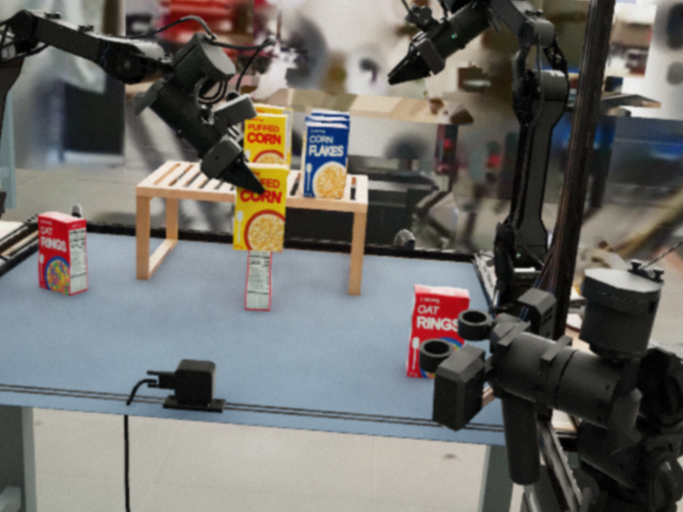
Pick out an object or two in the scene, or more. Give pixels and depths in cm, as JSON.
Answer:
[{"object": "wooden slatted shelf", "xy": [164, 177], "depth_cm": 160.9}, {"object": "yellow cereal box", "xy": [263, 230], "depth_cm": 129.8}, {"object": "blue cereal box", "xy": [318, 138], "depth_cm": 147.4}, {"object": "red cereal box", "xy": [57, 250], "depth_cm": 142.7}]

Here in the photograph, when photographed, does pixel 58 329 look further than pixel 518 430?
Yes

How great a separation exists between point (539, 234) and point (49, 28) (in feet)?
2.660

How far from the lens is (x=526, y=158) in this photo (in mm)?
1353

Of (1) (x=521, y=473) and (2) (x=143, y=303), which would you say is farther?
(2) (x=143, y=303)

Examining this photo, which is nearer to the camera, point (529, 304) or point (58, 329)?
point (529, 304)

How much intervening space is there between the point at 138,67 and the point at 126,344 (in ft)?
1.293

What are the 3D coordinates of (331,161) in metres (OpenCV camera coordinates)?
(-0.017, -0.162, 1.491)

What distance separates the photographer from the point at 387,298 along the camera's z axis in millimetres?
1532

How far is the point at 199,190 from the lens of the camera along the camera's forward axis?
58.80 inches

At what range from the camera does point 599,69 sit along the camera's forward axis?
3.105ft

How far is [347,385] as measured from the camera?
1.169m

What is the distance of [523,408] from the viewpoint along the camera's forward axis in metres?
0.777

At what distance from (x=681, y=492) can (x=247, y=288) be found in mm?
806

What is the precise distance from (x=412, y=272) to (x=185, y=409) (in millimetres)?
725

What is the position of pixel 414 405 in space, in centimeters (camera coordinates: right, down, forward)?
(9.5, 19.6, 112.5)

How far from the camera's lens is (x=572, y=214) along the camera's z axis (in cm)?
99.5

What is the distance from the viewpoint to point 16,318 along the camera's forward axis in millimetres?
1324
